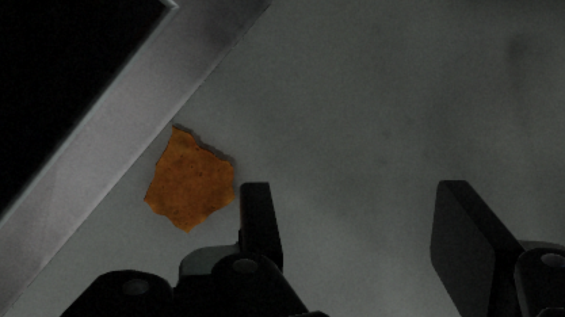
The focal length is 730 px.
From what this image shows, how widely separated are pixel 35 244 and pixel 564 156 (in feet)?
0.475

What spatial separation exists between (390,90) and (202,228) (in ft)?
0.206

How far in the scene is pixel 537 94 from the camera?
19.3 centimetres

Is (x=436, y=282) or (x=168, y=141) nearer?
(x=168, y=141)

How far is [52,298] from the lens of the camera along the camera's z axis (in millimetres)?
205

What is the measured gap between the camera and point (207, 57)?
0.182 metres

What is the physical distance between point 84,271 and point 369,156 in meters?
0.085

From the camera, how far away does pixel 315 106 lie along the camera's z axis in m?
0.190

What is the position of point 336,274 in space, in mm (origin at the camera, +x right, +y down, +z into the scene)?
(15, 33, 209)

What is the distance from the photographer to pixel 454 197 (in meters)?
0.160

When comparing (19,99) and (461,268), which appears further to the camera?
(19,99)

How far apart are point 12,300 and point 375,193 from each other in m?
0.106

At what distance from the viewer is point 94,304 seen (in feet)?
0.368

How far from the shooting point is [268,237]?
0.140 m

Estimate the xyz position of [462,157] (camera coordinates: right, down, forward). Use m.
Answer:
(0.048, 0.000, 0.198)

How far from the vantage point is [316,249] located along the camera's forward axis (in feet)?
0.674

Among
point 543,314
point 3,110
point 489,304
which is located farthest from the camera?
point 3,110

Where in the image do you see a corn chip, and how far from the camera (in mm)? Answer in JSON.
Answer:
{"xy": [183, 168], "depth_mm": 190}
